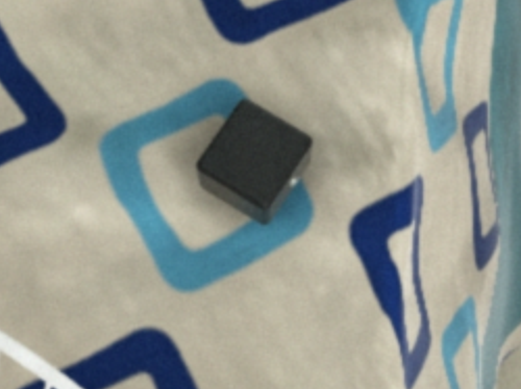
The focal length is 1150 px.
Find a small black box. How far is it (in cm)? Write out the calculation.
Location: (251, 177)
Edges: (226, 203), (282, 118)
Size in the image = sqrt((282 - 226)^2 + (203 - 118)^2) = 102 px
Physical size ≈ 2.5 cm
Distance = focal length * physical size / size in the image = 1150 * 2.5 / 102 = 28.2 cm
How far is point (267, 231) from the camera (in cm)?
28.7
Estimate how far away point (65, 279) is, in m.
0.283
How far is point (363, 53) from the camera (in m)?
0.307
